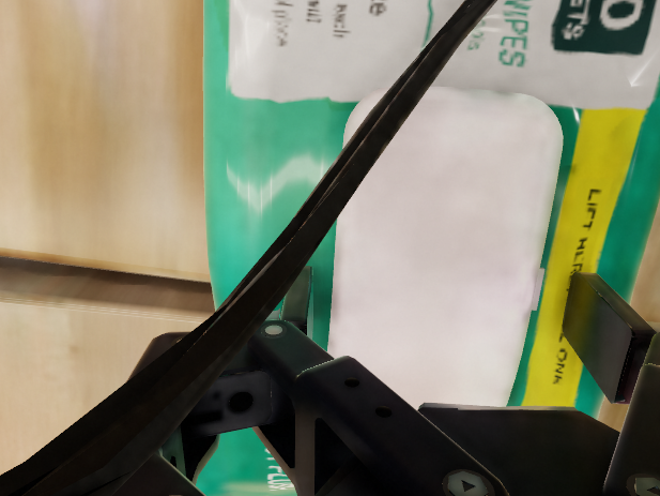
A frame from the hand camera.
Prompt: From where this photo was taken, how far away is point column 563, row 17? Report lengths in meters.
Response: Approximately 0.13 m

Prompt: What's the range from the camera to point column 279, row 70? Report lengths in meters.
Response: Approximately 0.14 m

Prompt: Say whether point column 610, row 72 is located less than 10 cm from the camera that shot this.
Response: No

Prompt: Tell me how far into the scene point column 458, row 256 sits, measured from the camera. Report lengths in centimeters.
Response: Approximately 15 cm

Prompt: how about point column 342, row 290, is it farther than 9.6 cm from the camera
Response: Yes

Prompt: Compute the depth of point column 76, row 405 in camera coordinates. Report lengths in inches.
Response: Approximately 9 in

